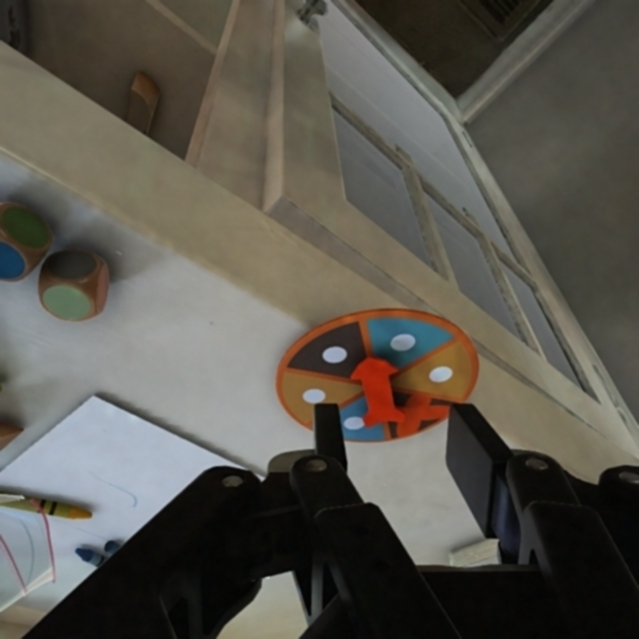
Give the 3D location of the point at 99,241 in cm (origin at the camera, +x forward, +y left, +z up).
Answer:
(19.7, 8.1, 2.9)

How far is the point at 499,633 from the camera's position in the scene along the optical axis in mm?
76

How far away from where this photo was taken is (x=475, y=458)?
0.459ft

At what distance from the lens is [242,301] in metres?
0.220

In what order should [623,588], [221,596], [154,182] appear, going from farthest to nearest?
[154,182], [221,596], [623,588]

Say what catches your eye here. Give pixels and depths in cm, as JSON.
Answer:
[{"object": "colourful round disc", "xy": [355, 352], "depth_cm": 24.0}, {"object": "yellow crayon", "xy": [66, 511], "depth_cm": 32.0}]

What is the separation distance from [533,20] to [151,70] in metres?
0.964

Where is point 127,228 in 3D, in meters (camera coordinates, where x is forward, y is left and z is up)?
(0.193, 0.070, 0.033)

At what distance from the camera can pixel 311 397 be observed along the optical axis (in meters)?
0.261

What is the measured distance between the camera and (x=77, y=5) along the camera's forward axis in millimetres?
482

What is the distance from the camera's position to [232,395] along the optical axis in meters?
0.262

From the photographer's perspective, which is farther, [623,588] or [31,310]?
[31,310]

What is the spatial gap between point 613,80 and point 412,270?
806 millimetres

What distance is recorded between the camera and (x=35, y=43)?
0.502m

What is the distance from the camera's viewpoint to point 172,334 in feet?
0.760

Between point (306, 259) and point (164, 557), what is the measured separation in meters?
0.190

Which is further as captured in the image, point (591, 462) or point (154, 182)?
point (591, 462)

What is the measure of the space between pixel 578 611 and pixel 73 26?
1.923 feet
